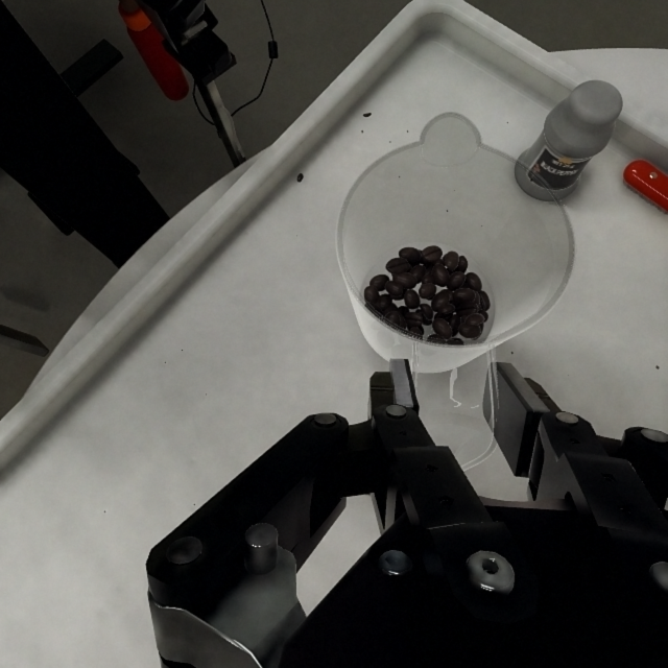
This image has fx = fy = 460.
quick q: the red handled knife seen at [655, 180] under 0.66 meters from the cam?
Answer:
Yes
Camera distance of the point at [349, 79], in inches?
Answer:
Relative to the camera, the point at [349, 79] sits at a depth of 12.4 inches.
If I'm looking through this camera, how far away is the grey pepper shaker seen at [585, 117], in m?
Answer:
The distance from the camera to the grey pepper shaker seen at [585, 117] is 0.252 meters.
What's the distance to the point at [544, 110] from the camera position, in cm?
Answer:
The point at [544, 110] lies at roughly 33.4 centimeters from the camera.
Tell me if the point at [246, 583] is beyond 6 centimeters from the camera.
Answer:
Yes
